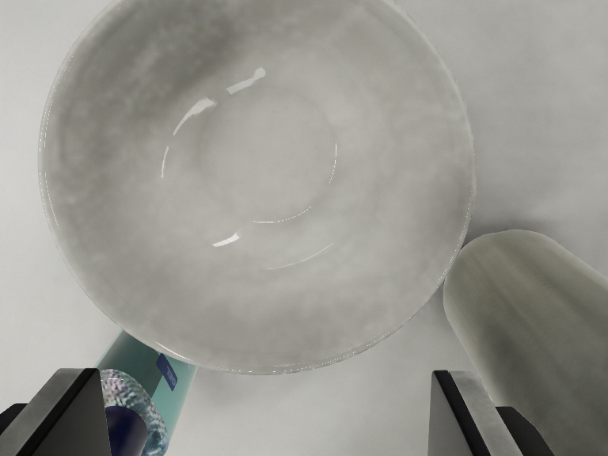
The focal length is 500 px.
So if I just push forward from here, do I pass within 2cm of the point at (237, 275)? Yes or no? no
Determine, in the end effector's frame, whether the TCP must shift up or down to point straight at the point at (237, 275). down
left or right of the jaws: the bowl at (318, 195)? right
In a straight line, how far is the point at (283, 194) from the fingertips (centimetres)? 16.3cm
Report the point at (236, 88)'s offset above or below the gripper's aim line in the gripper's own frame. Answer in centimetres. up 5.6cm
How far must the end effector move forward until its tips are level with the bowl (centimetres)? 16.2cm
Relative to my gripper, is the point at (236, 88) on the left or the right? left
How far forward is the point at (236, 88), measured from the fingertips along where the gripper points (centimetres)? 16.0cm
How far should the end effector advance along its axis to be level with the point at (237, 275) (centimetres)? 14.5cm
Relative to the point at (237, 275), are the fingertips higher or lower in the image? lower
